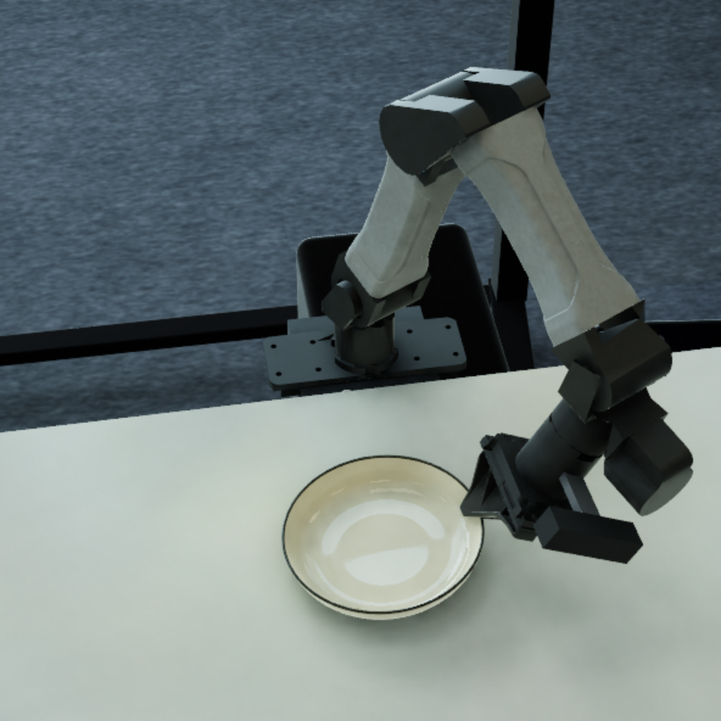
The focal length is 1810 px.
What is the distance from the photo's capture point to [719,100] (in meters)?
3.435

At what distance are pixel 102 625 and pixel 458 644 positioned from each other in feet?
1.028

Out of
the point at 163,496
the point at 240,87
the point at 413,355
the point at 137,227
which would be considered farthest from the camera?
the point at 240,87

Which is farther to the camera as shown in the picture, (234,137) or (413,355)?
(234,137)

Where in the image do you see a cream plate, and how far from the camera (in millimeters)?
(387, 512), 1669 millimeters

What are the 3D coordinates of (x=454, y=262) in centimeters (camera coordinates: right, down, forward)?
(11.4, -11.8, 218.0)

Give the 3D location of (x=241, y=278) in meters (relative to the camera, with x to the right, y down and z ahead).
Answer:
(-0.201, -0.139, 3.070)

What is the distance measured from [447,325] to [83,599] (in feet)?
1.587

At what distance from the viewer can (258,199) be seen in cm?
322.0

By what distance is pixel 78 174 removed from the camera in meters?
3.267

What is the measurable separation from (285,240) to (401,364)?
1.355 metres

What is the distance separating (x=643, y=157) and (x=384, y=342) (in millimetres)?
1640

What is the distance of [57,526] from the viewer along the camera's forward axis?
1.673 meters

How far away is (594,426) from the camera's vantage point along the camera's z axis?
1494mm

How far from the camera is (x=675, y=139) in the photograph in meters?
3.348

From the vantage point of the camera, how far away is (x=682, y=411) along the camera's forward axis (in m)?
1.782

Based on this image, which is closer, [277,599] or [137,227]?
[277,599]

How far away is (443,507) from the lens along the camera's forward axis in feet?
5.466
